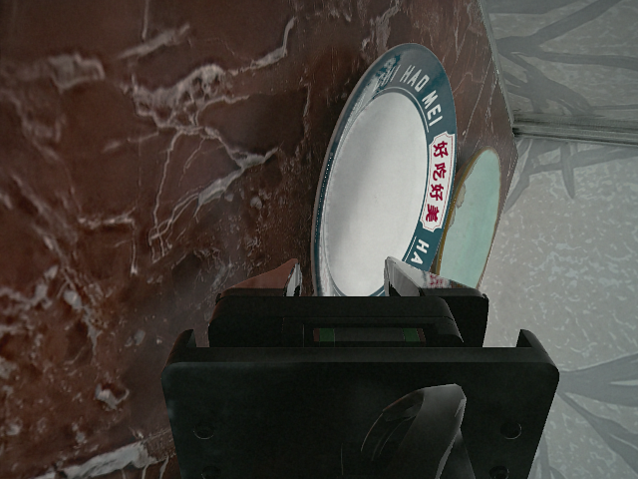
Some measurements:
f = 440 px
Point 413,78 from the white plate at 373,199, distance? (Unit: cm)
8.4 centimeters
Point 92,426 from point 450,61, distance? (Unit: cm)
37.3 centimeters
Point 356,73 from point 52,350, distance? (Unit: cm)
21.6 centimeters
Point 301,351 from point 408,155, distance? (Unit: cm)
25.2 centimeters
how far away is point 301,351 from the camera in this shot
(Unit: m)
0.113 meters
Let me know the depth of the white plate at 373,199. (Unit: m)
0.306 meters
